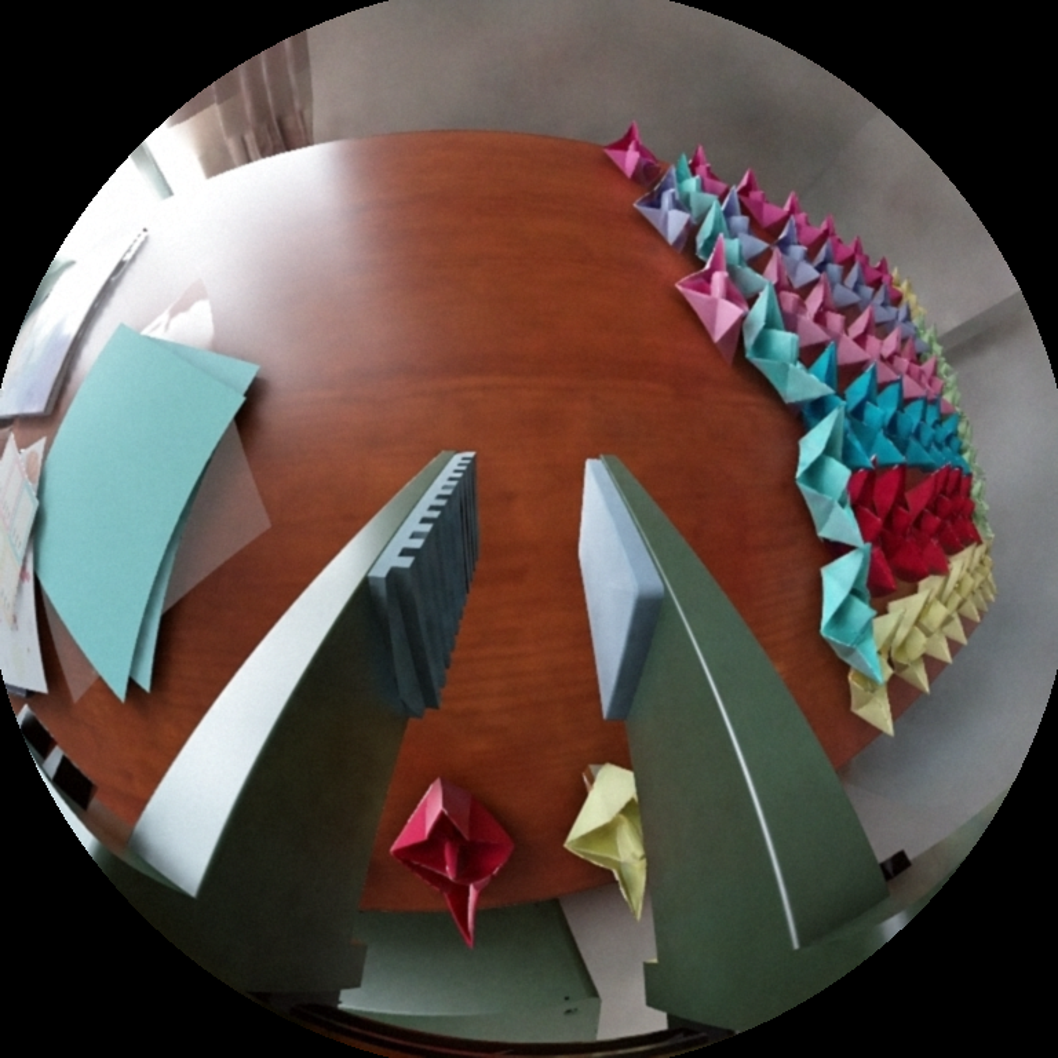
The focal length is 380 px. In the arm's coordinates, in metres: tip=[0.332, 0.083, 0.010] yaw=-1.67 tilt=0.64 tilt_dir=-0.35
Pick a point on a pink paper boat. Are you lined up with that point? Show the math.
Pink paper boat: pixel (723, 328)
Where the gripper would land if it went straight down: (502, 536)
Gap right in the image ≈ 0.102 m
Gap up in the image ≈ 0.108 m
Image right, in the arm's axes = (cos(yaw), sin(yaw)) = (cos(-1.67), sin(-1.67)) = (-0.099, -0.995)
Image up, in the arm's axes = (-sin(yaw), cos(yaw)) = (0.995, -0.099)
Move = gap right × image right + gap up × image up = 0.102 × (-0.099, -0.995) + 0.108 × (0.995, -0.099) = (0.097, -0.112) m
Goal = tip + move = (0.332, 0.083) + (0.097, -0.112) = (0.429, -0.029) m
Distance to move = √(0.097² + (-0.112)²) = 0.148 m
Lined up (within 0.02 m)? 0.148 ≥ 0.02, so no
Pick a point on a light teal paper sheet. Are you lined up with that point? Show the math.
Light teal paper sheet: pixel (153, 408)
Where the gripper would land if it went straight down: (502, 536)
Gap right in the image ≈ -0.168 m
Gap up in the image ≈ 0.048 m
Image right, in the arm's axes = (cos(yaw), sin(yaw)) = (cos(-1.67), sin(-1.67)) = (-0.099, -0.995)
Image up, in the arm's axes = (-sin(yaw), cos(yaw)) = (0.995, -0.099)
Move = gap right × image right + gap up × image up = -0.168 × (-0.099, -0.995) + 0.048 × (0.995, -0.099) = (0.064, 0.162) m
Goal = tip + move = (0.332, 0.083) + (0.064, 0.162) = (0.396, 0.245) m
Distance to move = √(0.064² + 0.162²) = 0.174 m
Lined up (within 0.02 m)? 0.174 ≥ 0.02, so no
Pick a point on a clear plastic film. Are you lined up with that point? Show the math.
Clear plastic film: pixel (216, 531)
Where the gripper would land if it went straight down: (502, 536)
Gap right in the image ≈ -0.113 m
Gap up in the image ≈ -0.005 m
Image right, in the arm's axes = (cos(yaw), sin(yaw)) = (cos(-1.67), sin(-1.67)) = (-0.099, -0.995)
Image up, in the arm's axes = (-sin(yaw), cos(yaw)) = (0.995, -0.099)
Move = gap right × image right + gap up × image up = -0.113 × (-0.099, -0.995) + (-0.005) × (0.995, -0.099) = (0.006, 0.113) m
Goal = tip + move = (0.332, 0.083) + (0.006, 0.113) = (0.338, 0.196) m
Distance to move = √(0.006² + 0.113²) = 0.113 m
Lined up (within 0.02 m)? 0.113 ≥ 0.02, so no
